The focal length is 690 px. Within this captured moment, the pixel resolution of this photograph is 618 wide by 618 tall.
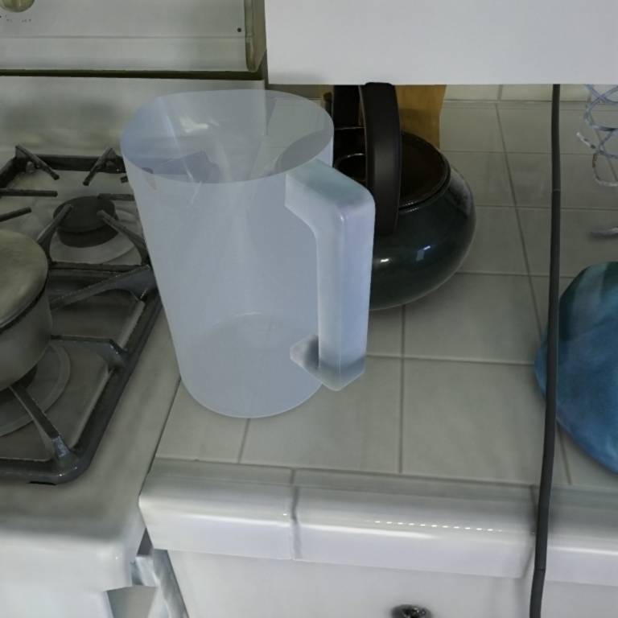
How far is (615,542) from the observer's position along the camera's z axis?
0.430 meters

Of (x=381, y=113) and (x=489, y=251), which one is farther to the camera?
(x=489, y=251)

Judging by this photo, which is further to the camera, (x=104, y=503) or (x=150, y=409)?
(x=150, y=409)

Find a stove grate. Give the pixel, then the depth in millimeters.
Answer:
[63, 469], 477 millimeters

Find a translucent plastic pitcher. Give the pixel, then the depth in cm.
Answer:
[224,206], 38.3 cm

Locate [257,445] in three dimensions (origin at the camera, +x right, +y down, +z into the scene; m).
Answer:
(-0.036, 0.097, 0.493)

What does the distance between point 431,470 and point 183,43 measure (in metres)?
0.538

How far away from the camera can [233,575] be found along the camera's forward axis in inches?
20.74

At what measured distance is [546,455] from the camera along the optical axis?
1.438 ft

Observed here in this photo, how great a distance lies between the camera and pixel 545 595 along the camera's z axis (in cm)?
49.1

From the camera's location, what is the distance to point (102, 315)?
0.666 meters

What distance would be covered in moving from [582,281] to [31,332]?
422 millimetres

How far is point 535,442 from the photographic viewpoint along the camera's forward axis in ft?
1.595

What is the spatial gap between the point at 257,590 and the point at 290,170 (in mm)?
336

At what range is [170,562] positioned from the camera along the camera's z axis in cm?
54.7

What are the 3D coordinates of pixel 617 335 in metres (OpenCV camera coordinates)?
(0.217, 0.018, 0.488)

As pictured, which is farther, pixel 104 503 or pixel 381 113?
pixel 381 113

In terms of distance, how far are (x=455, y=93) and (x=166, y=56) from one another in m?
0.367

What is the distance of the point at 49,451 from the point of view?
0.494m
